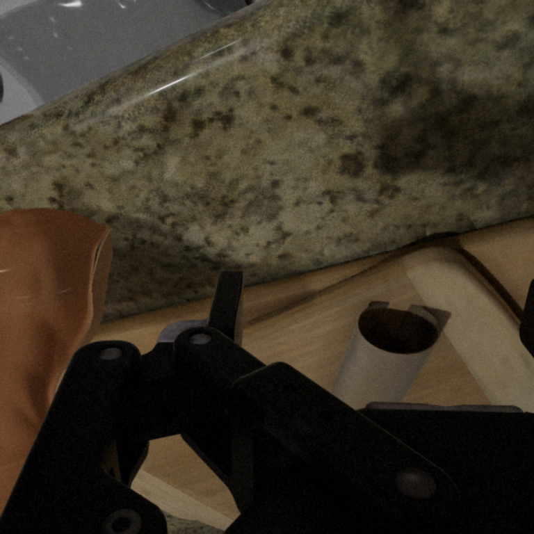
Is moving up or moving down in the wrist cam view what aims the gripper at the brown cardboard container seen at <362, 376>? To be aimed dead at the brown cardboard container, I should move in my camera view down.
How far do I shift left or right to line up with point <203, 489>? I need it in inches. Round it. The left/right displacement of point <203, 489> relative to the tool tip is 4in left.
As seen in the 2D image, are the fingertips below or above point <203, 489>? The fingertips appear above point <203, 489> in the 2D image.
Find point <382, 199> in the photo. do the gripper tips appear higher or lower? In the photo, the gripper tips appear lower than point <382, 199>.
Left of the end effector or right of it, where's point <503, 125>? To center on point <503, 125>, the arm must translate right.
